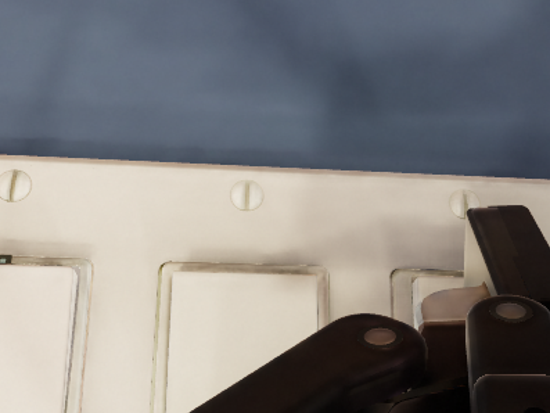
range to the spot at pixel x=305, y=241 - 7.3in
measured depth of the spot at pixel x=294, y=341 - 6.8in
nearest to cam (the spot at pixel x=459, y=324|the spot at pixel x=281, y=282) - The spot at pixel x=459, y=324
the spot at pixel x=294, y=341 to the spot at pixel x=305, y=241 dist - 0.9in
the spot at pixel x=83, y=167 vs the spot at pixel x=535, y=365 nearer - The spot at pixel x=535, y=365
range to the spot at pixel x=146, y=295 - 7.0in
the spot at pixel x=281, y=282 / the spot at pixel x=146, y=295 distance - 1.0in
